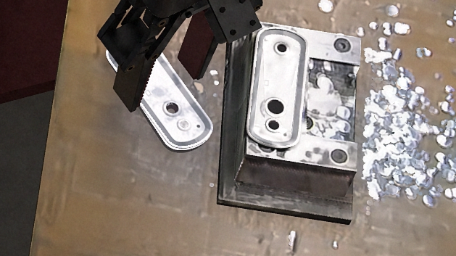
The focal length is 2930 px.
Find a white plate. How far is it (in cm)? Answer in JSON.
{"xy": [162, 78], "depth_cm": 204.1}
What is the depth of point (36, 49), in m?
2.885
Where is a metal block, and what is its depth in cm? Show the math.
Location: (314, 75)
Edges: (284, 215), (296, 27)
Size in pixels = √((296 − 284)² + (215 − 27)²) = 188 px
Real size ≈ 13.3 cm
Distance from the camera = focal length × real size ÷ size in pixels = 2930 × 13.3 ÷ 188 = 207.3 cm
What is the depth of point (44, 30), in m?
2.899
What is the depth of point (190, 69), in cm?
203.3
